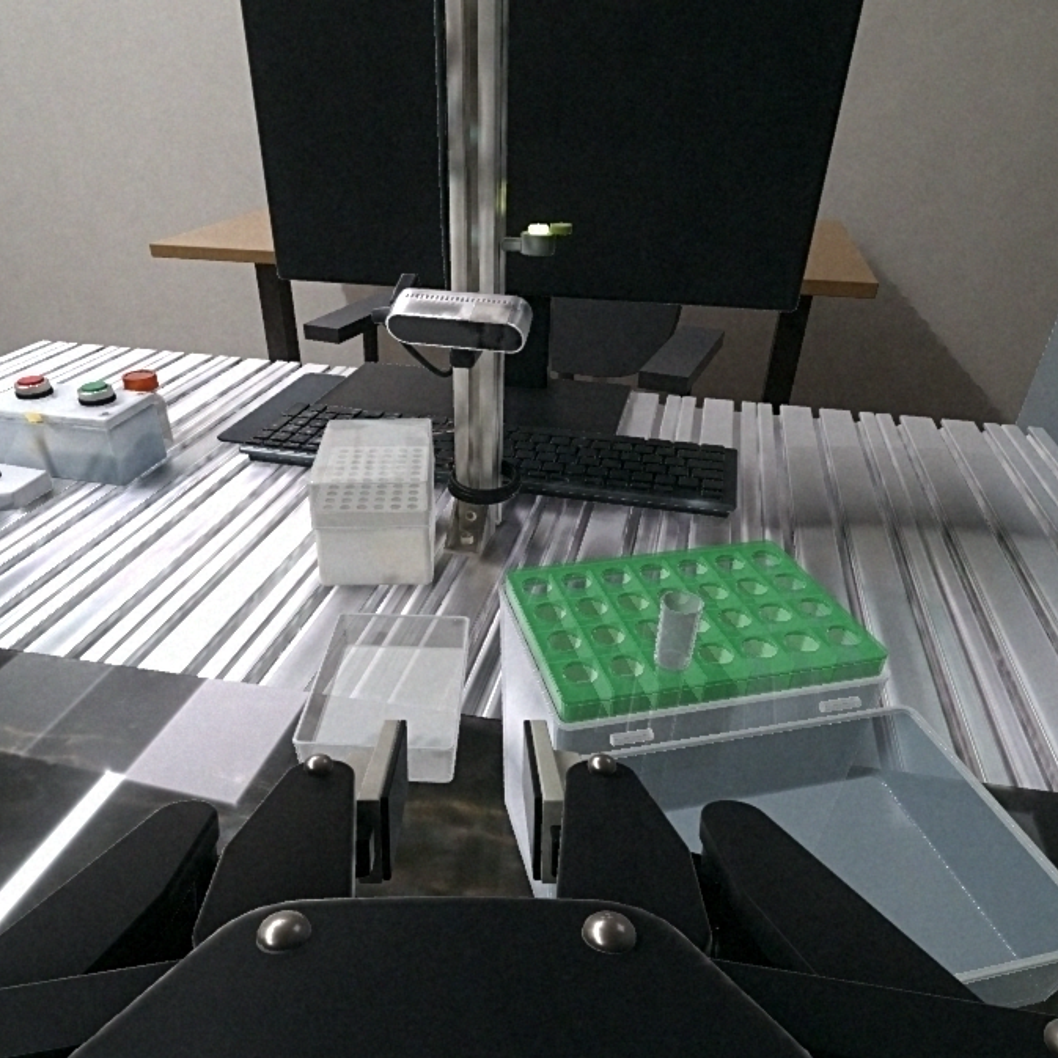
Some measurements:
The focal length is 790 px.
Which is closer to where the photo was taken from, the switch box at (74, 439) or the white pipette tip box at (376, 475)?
The white pipette tip box.

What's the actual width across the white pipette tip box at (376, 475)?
Around 89 mm.

